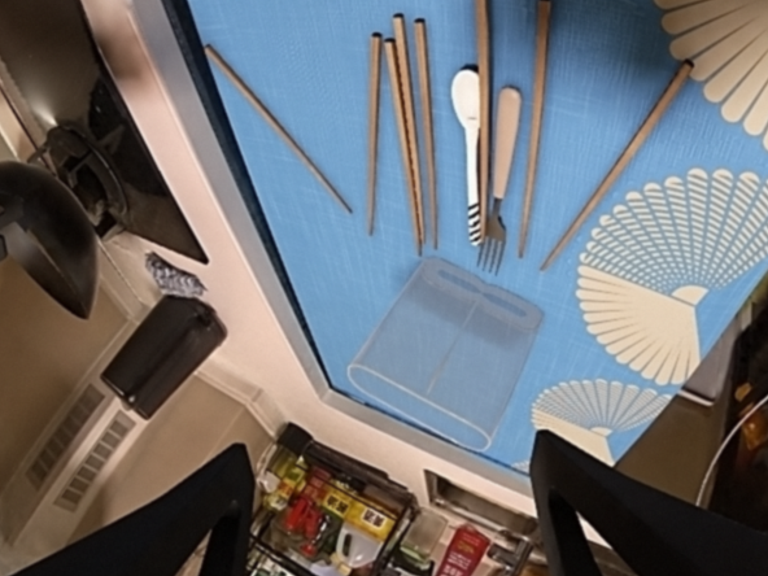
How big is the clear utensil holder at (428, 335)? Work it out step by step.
Real size ≈ 15.3 cm
Edge pixels: (412, 419), (482, 280)
Apparent size = √((482 - 412)² + (419 - 280)²) = 156 px
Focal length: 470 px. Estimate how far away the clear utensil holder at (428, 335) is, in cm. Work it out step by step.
Distance from the camera = focal length · real size / apparent size = 470 · 15.3 / 156 = 46.1 cm
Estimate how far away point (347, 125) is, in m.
0.393
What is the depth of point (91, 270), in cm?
60.2
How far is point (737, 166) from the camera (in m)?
0.227
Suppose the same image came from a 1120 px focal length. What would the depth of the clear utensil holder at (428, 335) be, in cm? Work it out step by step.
Distance from the camera = focal length · real size / apparent size = 1120 · 15.3 / 156 = 109.8 cm
